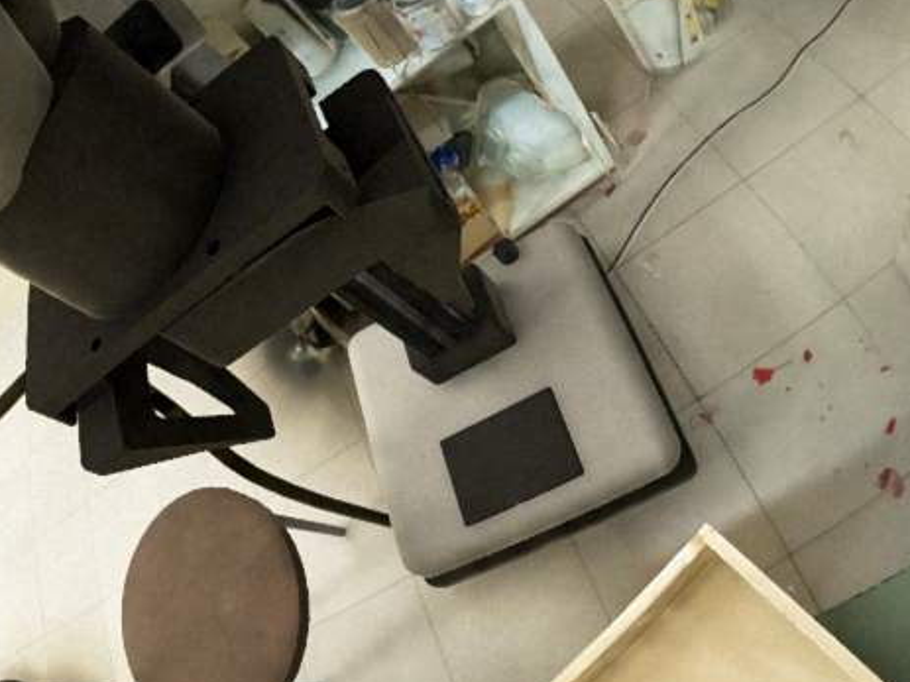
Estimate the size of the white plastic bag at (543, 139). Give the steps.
Real span ≈ 21.5 cm
Endpoints: (475, 114), (581, 153)
Span in the image = √((581 − 475)² + (153 − 114)²) = 113 px
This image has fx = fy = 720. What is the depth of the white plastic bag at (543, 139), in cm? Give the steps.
Distance = focal length × real span ÷ span in the image = 720 × 21.5 ÷ 113 = 137.0 cm
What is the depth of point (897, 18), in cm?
118.3
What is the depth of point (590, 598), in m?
1.079
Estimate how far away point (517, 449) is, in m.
1.043
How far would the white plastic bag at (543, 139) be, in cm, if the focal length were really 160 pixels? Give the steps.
Distance = focal length × real span ÷ span in the image = 160 × 21.5 ÷ 113 = 30.4 cm
